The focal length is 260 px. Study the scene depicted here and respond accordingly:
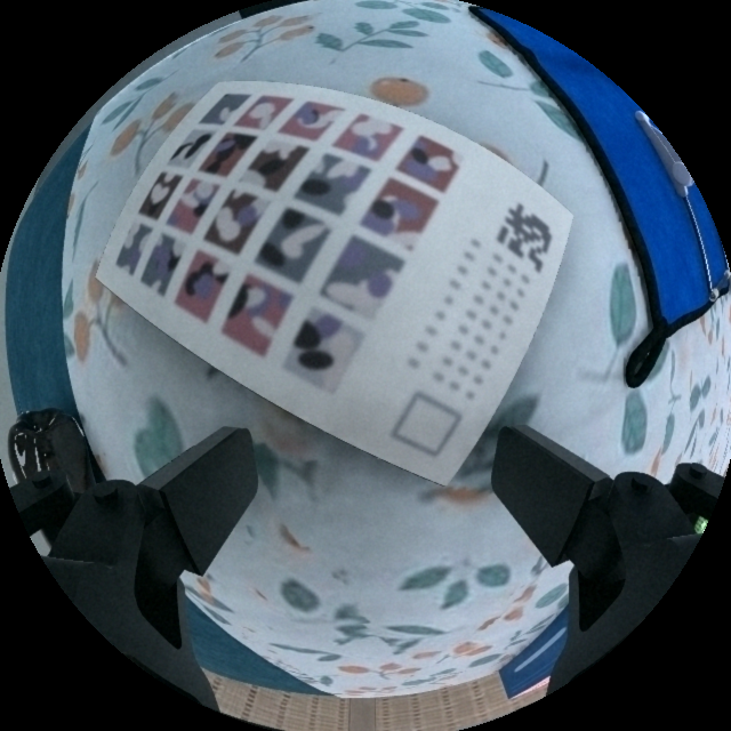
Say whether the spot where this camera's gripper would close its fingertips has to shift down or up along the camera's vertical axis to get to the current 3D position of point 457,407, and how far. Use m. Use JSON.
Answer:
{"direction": "up", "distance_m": 0.017}

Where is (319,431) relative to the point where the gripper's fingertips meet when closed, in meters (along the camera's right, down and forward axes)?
(-0.018, -0.006, 0.011)

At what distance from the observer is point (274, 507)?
84mm

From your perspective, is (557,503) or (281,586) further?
(281,586)

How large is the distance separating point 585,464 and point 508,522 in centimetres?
7.0

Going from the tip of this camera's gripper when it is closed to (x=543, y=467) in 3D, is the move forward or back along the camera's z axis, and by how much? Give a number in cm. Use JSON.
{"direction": "back", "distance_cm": 2.4}

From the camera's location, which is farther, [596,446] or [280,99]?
[596,446]

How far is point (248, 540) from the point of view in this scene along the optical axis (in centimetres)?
8.6

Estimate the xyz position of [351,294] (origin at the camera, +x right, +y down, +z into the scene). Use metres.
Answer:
(-0.003, -0.016, 0.058)

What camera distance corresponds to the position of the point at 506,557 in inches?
3.48

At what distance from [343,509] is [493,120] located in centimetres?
16.7

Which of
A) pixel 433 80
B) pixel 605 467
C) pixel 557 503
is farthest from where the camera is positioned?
pixel 605 467

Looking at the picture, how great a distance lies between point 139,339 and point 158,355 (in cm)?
1.3

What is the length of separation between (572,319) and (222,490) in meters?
0.124

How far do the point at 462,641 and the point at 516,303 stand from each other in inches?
8.76

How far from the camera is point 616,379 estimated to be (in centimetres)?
7.8

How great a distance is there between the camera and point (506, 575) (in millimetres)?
90

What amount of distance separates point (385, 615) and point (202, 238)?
0.598 feet

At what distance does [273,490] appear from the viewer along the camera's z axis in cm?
8.3

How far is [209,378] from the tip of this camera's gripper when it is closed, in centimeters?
6.2

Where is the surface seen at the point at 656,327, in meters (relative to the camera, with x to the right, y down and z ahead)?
(0.142, -0.019, 0.068)

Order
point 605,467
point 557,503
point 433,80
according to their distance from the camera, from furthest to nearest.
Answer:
point 605,467, point 433,80, point 557,503

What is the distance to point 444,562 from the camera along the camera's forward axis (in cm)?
8.8

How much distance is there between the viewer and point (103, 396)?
0.258 feet

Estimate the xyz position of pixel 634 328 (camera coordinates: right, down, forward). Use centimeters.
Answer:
(12.9, -1.8, 7.6)

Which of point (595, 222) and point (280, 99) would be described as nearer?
point (280, 99)

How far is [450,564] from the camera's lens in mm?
88
